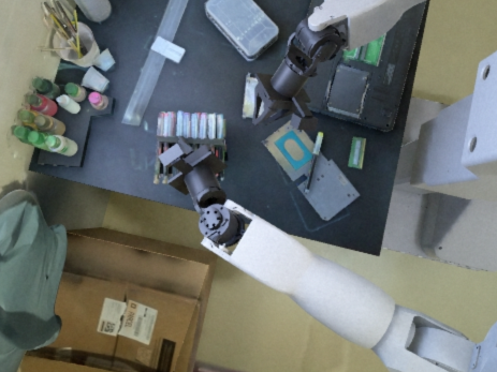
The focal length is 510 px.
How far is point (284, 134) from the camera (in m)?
1.160
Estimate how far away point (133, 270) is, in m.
1.458
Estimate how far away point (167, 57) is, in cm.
118.7
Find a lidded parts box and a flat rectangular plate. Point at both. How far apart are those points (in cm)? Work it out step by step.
Lidded parts box: pixel (237, 25), depth ≈ 115.3 cm
Flat rectangular plate: pixel (331, 183), depth ≈ 114.1 cm
Gap in the image plane ≈ 41.3 cm
Depth gap = 115.3 − 114.1 = 1.2 cm
Distance = √(gap in the image plane² + depth gap²) = √(41.3² + 1.2²) = 41.3 cm
